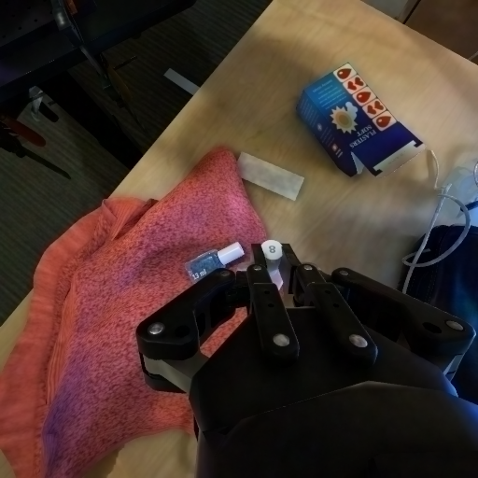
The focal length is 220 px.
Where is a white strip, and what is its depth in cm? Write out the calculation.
Position in the image: (270, 179)
Opposite edges: (263, 187), (273, 164)
Apparent size = sqrt((273 - 263)**2 + (187 - 164)**2) = 25 px
True size ~ 3.6 cm
Depth = focal length * true size / apparent size = 220 * 3.6 / 25 = 31.7 cm
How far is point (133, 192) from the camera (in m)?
0.312
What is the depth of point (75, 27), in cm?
31.2
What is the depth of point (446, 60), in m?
0.329
